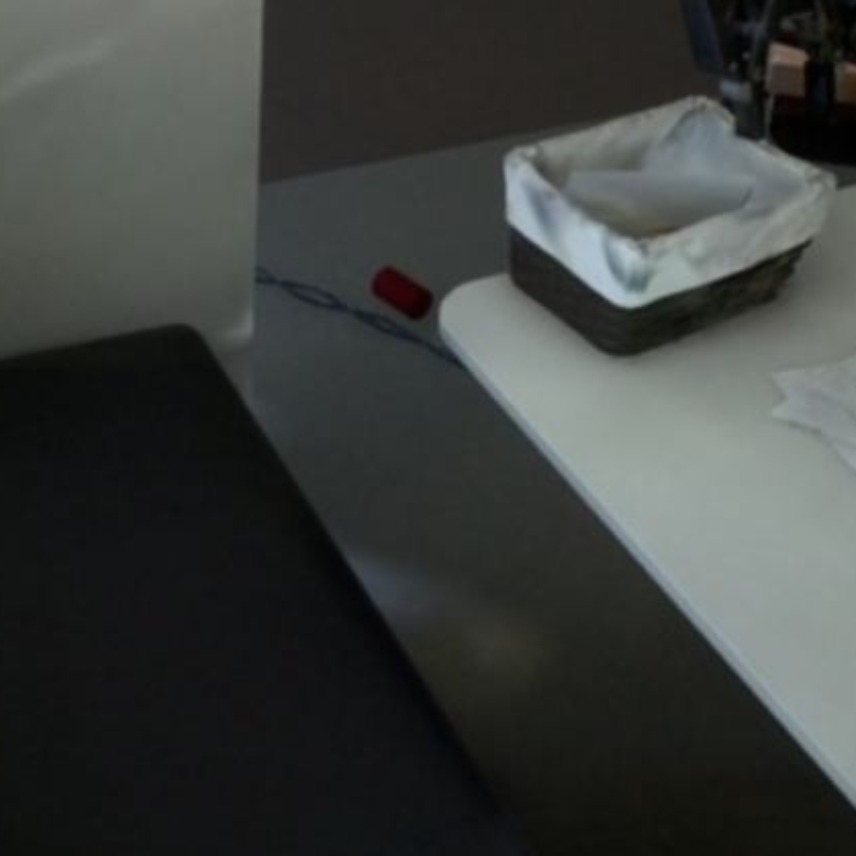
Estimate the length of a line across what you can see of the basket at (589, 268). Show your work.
True span ~ 22.1 cm
Edges: (508, 271), (833, 175)
Apparent span = sqrt((833 - 508)**2 + (271 - 175)**2) = 339 px
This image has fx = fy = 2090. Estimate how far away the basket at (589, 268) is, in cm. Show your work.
Distance = focal length * true span / apparent span = 2090 * 22.1 / 339 = 136.3 cm
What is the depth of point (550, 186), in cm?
133.0
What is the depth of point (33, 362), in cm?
172.8
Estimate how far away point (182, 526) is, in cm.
156.0
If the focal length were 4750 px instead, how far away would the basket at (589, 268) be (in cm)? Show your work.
Distance = focal length * true span / apparent span = 4750 * 22.1 / 339 = 309.7 cm
